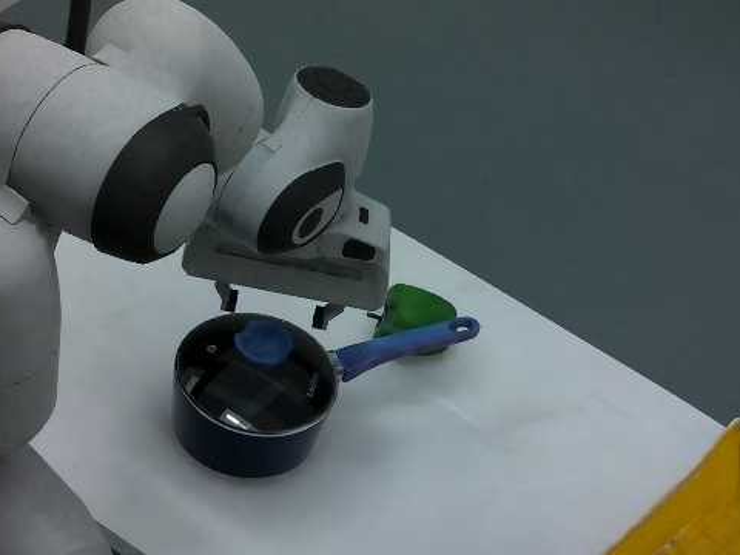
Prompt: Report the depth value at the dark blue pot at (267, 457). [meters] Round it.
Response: That's 1.8 meters.

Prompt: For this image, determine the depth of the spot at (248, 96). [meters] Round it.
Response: That's 1.3 meters.

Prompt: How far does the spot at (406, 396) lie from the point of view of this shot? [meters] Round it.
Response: The depth is 2.0 meters.

